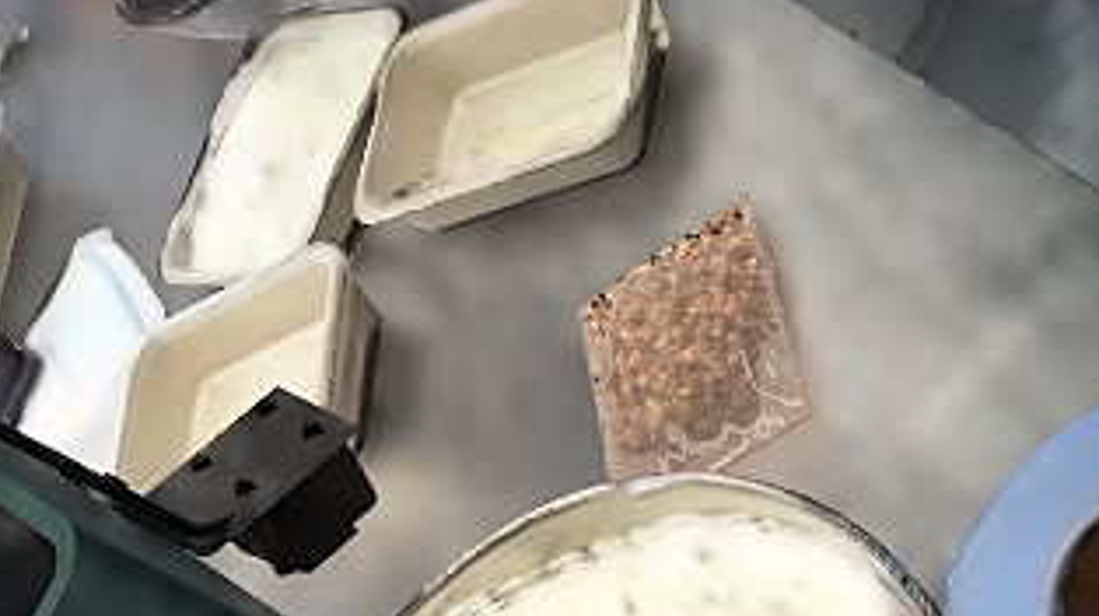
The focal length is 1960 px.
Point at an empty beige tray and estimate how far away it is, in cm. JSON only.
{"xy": [523, 78], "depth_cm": 108.1}
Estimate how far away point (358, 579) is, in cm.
101.6
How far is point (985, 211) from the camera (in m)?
0.82
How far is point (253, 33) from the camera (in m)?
1.20
